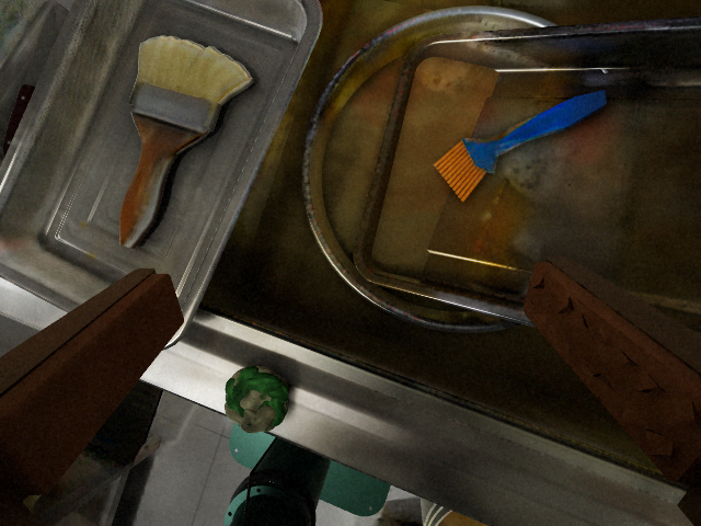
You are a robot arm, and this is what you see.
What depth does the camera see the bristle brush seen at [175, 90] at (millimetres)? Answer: I'd estimate 262 mm.
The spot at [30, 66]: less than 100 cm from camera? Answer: Yes
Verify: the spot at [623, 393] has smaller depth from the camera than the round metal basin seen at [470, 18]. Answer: Yes
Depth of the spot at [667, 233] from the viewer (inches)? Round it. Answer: Depth: 11 in.
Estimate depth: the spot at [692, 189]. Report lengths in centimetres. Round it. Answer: That's 28 cm.
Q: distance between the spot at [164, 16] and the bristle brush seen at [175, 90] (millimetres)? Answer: Best guess: 80 mm.
